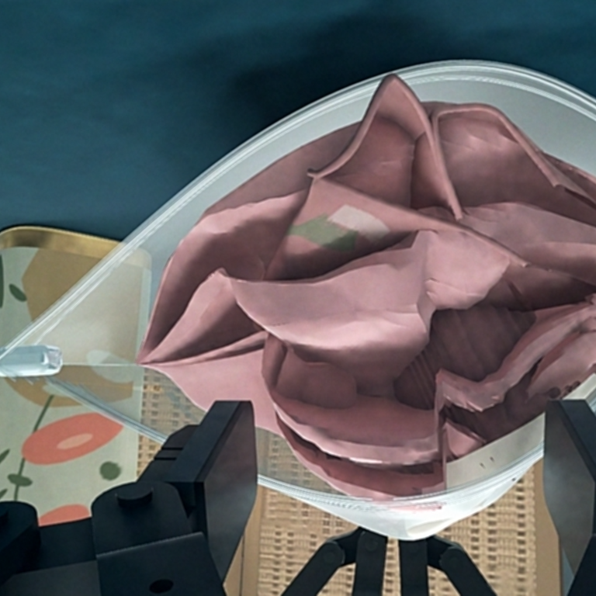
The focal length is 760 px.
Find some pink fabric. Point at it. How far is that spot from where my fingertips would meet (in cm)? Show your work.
Where the fingertips would meet: at (398, 449), depth ≈ 15.1 cm
Pink fabric: at (396, 247), depth ≈ 15.3 cm
Forward = object depth - fingertip depth = 15.3 - 15.1 = 0.2 cm
Right of the fingertips ≈ 0.0 cm
Down from the fingertips ≈ -4.0 cm
Total distance = √(forward² + right² + down²) = √(0.2² + 0.0² + (-4.0)²) = 4.0 cm
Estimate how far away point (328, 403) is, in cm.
17.7
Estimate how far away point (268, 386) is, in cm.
16.2
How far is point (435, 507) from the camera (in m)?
0.161
